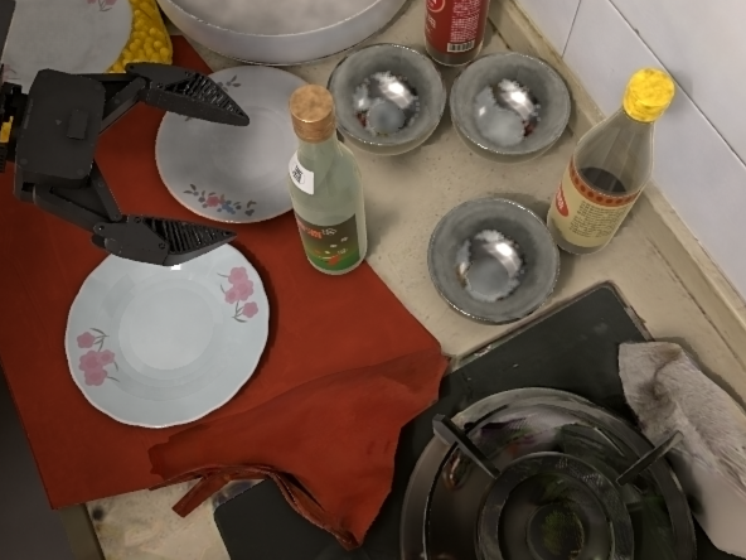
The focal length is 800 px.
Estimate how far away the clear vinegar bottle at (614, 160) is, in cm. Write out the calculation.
Actual size ≈ 6.2 cm
Opposite edges: (577, 142), (650, 179)
Size in the image = sqrt((650 - 577)^2 + (179 - 142)^2) = 82 px
Distance = focal length * actual size / size in the image = 800 * 6.2 / 82 = 60.5 cm
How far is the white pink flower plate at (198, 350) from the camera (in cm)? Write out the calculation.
Actual size ≈ 17.1 cm
Opposite edges: (65, 347), (268, 329)
Size in the image = sqrt((268 - 65)^2 + (347 - 329)^2) = 204 px
Distance = focal length * actual size / size in the image = 800 * 17.1 / 204 = 67.1 cm
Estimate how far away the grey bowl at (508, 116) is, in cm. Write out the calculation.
Actual size ≈ 11.3 cm
Opposite edges: (449, 107), (570, 107)
Size in the image = 570 - 449 = 121 px
Distance = focal length * actual size / size in the image = 800 * 11.3 / 121 = 74.7 cm
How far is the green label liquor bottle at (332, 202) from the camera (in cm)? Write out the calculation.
Actual size ≈ 5.6 cm
Opposite edges: (293, 211), (362, 197)
Size in the image = sqrt((362 - 293)^2 + (211 - 197)^2) = 70 px
Distance = focal length * actual size / size in the image = 800 * 5.6 / 70 = 64.0 cm
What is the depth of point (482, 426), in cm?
65.0
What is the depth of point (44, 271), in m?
0.725
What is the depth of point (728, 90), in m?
0.575
